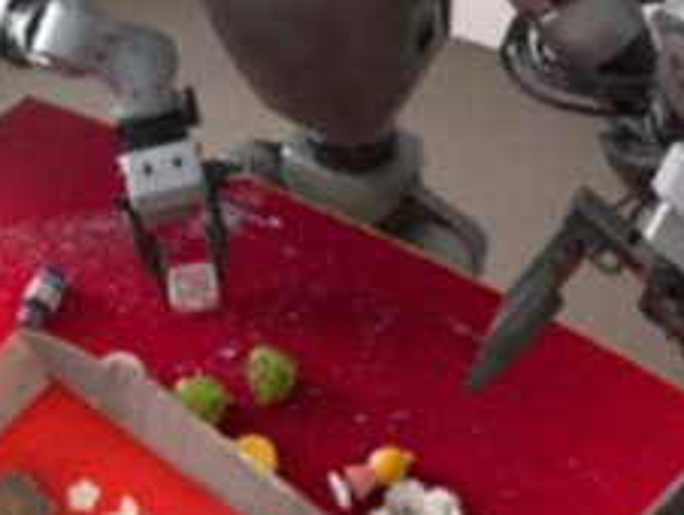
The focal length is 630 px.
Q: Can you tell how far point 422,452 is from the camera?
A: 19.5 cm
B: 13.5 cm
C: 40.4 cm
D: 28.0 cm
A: C: 40.4 cm
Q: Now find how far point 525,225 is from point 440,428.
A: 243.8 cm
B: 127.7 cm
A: B: 127.7 cm
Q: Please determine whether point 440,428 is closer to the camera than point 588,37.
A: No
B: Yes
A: A: No
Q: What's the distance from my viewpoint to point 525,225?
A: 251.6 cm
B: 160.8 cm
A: B: 160.8 cm
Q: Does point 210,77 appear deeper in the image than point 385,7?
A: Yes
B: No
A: A: Yes
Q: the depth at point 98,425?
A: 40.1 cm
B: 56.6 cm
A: A: 40.1 cm
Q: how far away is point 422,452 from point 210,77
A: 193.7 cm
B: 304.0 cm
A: A: 193.7 cm
